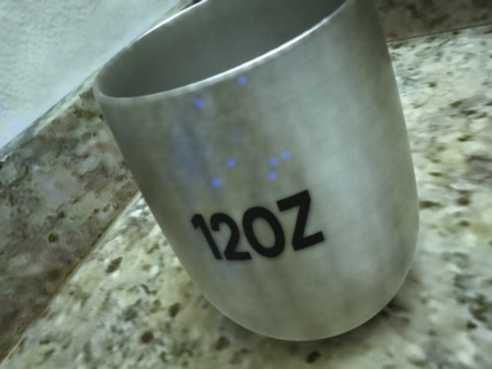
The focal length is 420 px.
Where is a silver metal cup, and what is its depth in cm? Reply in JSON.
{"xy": [300, 227], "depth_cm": 10.7}
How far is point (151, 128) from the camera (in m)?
0.101
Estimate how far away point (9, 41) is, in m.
0.230
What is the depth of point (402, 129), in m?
0.116
